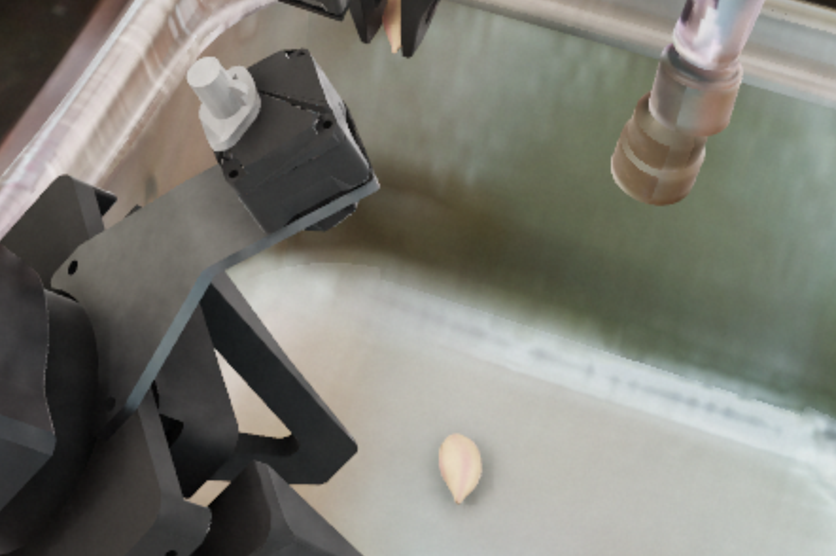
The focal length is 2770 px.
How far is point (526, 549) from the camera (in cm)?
119.0
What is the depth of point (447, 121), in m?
1.22
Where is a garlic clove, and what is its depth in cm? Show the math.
Location: (462, 481)
Opposite edges: (447, 436), (472, 487)
Apparent span = √((472 - 447)² + (487 - 436)²) = 57 px
True span ≈ 2.6 cm
Distance from the camera = focal length · true span / apparent span = 2770 · 2.6 / 57 = 126.4 cm
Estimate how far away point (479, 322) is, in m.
1.26
